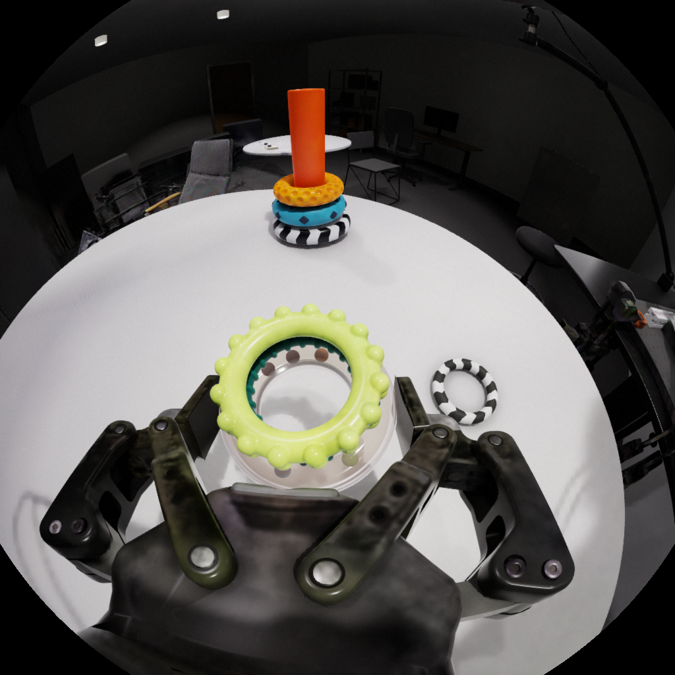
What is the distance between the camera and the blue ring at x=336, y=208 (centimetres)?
That's 30.7 cm.

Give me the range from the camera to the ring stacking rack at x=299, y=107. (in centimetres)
It's about 21.2 cm away.

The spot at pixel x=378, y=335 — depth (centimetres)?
24.4 cm, roughly.

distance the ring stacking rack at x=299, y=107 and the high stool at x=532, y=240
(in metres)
The distance is about 1.485 m.

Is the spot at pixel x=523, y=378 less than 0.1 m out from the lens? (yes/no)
no

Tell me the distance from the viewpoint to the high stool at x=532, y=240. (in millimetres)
Somewhere near 1157 mm.

